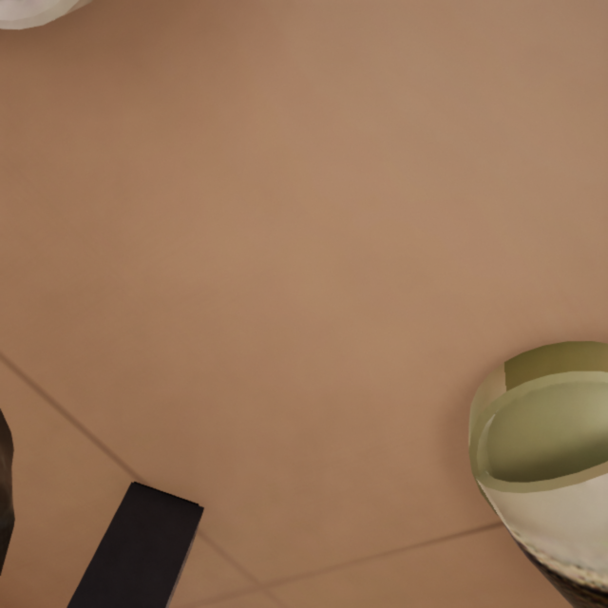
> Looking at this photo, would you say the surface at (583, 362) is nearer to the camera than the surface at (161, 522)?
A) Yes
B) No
A
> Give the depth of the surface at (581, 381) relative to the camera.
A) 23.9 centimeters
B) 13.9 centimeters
A
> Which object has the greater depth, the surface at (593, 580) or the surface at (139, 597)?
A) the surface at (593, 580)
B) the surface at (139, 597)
B
